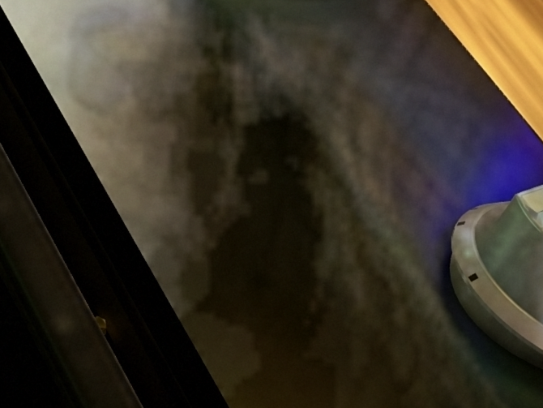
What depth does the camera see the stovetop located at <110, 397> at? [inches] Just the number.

15.5

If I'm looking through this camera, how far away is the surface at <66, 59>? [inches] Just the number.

18.2

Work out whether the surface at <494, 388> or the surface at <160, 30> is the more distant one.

surface at <160, 30>

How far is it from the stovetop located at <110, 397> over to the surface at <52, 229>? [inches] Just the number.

2.3

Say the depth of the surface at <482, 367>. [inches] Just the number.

16.2

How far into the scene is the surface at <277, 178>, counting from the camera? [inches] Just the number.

17.4

